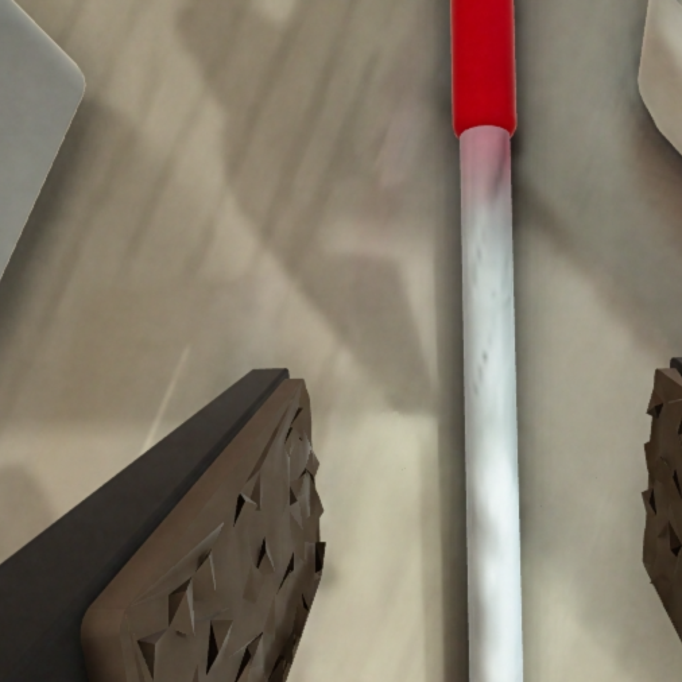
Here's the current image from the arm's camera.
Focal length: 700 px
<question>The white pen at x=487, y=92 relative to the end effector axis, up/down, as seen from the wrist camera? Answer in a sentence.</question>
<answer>In the gripper's frame, the white pen sits relative to its pointing line, up or down, at 5 cm up.</answer>
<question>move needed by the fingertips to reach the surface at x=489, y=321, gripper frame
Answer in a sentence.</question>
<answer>From the current fingertip position, the surface at x=489, y=321 is reached by moving 0 cm right, 1 cm up and 4 cm forward.</answer>
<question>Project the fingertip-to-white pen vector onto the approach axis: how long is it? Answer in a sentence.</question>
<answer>Along the tool axis, the white pen sits beyond the tool tip by 6 cm.</answer>
